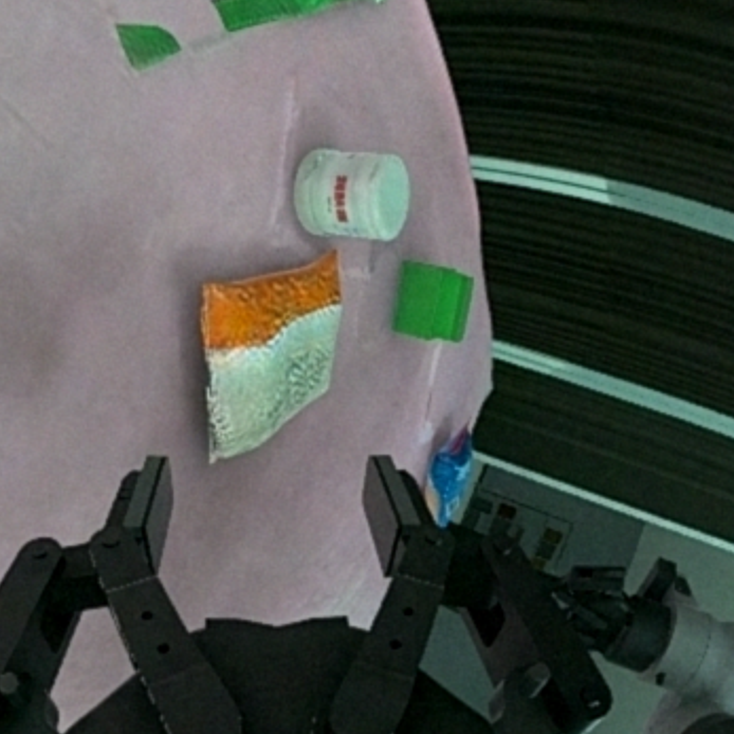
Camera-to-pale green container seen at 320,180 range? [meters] around 0.243 meters
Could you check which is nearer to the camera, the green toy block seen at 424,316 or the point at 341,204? the point at 341,204
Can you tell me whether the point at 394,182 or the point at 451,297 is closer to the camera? the point at 394,182
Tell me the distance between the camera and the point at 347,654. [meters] around 0.082 meters
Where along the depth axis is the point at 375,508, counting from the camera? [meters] around 0.145 meters
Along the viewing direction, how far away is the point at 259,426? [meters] around 0.223 meters
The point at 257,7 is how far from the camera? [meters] around 0.186 meters
